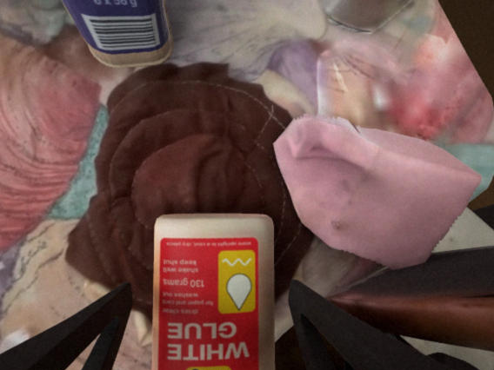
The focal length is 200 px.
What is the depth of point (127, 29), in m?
0.12
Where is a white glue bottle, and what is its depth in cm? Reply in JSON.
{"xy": [236, 333], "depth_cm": 9.6}
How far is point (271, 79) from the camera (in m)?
0.16
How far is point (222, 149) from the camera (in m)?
0.15
